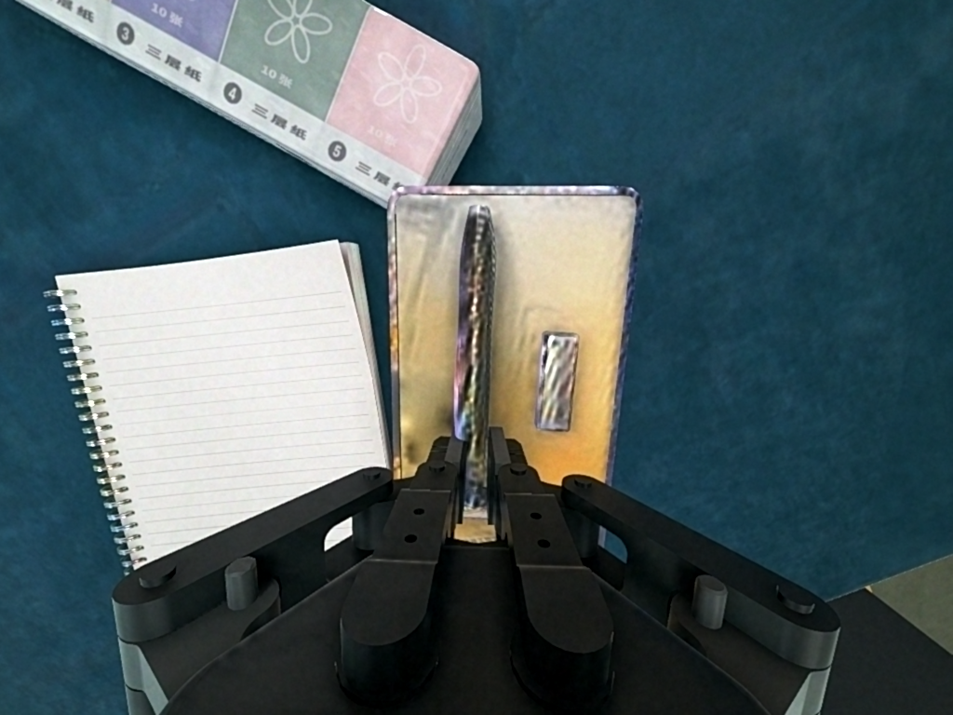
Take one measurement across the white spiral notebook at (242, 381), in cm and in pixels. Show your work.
Physical span ≈ 19.7 cm
Edge pixels: (81, 428), (374, 344)
Span in pixels = √((374 − 81)² + (428 − 344)²) = 305 px
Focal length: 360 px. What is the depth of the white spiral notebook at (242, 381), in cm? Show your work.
Depth = focal length × physical span / span in pixels = 360 × 19.7 / 305 = 23.3 cm
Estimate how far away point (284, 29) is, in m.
0.158
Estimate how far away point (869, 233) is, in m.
0.204
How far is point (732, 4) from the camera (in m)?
0.189
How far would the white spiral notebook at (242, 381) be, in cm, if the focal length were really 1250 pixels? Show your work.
Depth = focal length × physical span / span in pixels = 1250 × 19.7 / 305 = 80.7 cm
